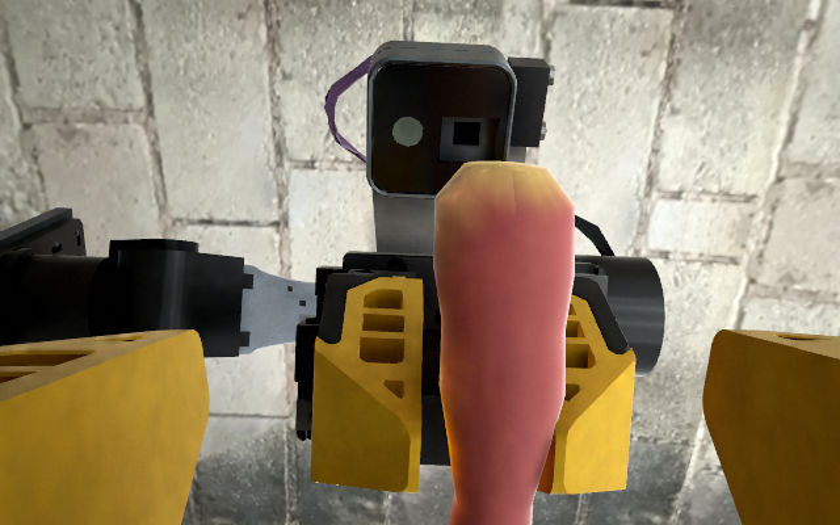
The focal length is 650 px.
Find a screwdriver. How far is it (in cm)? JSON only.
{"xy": [508, 290], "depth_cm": 11.6}
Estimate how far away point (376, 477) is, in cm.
13.7
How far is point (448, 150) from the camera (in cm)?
19.5
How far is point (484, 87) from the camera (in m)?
0.18
